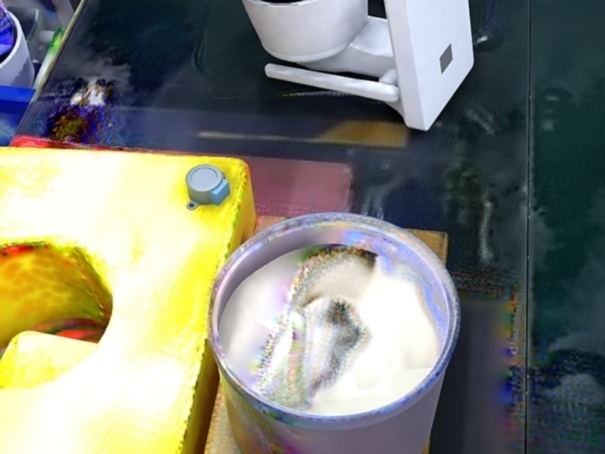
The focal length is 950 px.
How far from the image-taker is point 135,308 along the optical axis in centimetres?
60.1

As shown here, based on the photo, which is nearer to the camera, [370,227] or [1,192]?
[370,227]

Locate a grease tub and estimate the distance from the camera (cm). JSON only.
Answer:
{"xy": [354, 381], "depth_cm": 50.1}

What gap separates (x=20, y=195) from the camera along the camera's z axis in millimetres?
675

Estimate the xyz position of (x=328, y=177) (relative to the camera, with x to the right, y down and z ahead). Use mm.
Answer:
(22, -40, 779)

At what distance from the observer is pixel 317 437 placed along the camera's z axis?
463mm

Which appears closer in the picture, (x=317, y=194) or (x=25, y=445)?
(x=25, y=445)

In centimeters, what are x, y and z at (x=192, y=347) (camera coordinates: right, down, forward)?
(-6.7, 7.3, 57.9)

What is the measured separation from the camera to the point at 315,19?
2.551 ft

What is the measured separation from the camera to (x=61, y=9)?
3.598 ft

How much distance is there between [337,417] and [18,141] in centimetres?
50.0

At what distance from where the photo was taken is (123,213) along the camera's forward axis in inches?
25.80

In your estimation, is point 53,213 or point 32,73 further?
point 32,73

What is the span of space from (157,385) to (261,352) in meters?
0.084

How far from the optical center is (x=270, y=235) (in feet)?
1.718

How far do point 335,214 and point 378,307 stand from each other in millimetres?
57

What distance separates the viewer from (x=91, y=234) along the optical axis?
2.116 ft

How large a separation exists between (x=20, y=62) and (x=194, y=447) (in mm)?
587
